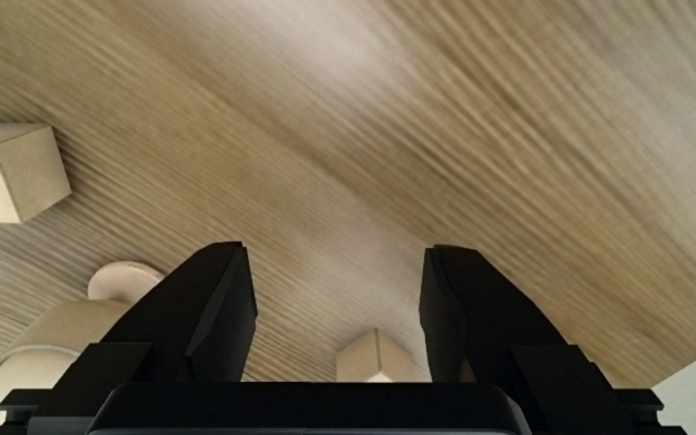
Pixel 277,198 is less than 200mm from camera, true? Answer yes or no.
Yes
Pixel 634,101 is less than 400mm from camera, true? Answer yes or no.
Yes
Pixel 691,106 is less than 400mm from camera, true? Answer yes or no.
Yes
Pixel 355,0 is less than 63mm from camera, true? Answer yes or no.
No
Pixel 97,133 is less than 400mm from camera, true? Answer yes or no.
Yes
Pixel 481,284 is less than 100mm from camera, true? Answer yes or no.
Yes
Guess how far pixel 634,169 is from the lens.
167mm
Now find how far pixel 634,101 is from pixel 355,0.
118mm
